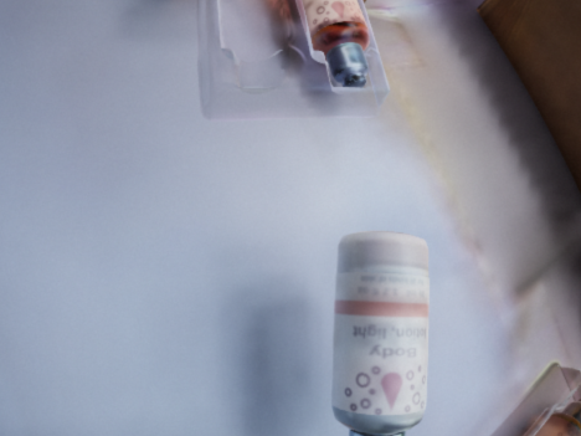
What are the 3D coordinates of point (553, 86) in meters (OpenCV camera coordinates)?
(0.167, -0.083, 0.214)

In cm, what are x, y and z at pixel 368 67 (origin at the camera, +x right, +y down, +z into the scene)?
(3.4, -6.7, 17.1)

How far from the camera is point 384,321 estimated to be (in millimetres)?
106

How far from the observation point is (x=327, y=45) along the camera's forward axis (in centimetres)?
16.9

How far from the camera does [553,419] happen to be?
0.516ft

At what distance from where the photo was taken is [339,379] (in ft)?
0.360

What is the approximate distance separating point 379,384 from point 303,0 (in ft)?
0.538

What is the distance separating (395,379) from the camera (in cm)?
10.3

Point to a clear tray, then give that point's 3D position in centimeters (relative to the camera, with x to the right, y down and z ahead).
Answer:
[253,57], at (-1.8, -7.3, 17.7)

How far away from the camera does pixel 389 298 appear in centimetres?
10.8

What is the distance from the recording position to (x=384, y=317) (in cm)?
10.7

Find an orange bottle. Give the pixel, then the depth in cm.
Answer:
(329, 10), 16.5 cm

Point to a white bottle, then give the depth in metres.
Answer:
(364, 340), 0.107 metres

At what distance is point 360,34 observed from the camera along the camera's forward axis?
16.7cm
